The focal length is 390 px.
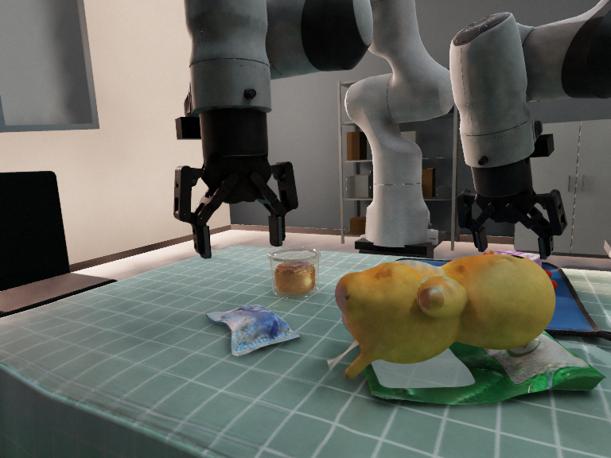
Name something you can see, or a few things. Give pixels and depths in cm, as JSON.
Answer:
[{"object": "yellow plush toy", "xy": [500, 290], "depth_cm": 33.9}, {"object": "clear round tub", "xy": [302, 275], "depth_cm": 59.2}]

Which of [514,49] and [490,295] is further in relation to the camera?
[514,49]

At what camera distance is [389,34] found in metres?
0.78

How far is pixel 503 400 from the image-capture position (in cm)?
32.5

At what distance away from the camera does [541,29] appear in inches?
19.47

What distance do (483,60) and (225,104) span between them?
31.2 cm

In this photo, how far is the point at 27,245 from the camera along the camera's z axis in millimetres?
1598

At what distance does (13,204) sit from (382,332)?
173.6cm

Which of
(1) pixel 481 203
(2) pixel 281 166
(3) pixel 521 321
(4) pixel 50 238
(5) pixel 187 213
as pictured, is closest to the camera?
(3) pixel 521 321

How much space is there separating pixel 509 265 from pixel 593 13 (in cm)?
32.9

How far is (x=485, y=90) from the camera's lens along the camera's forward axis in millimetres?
477

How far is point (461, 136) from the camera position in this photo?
1.771 feet

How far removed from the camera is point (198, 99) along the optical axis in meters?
0.41

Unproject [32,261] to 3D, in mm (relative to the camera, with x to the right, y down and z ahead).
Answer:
(-1143, 138, 1617)

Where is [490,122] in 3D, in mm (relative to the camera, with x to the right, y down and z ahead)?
(237, -136, 495)

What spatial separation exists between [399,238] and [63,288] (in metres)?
1.35

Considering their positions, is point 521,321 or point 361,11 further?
point 361,11

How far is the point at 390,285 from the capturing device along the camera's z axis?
1.113 feet
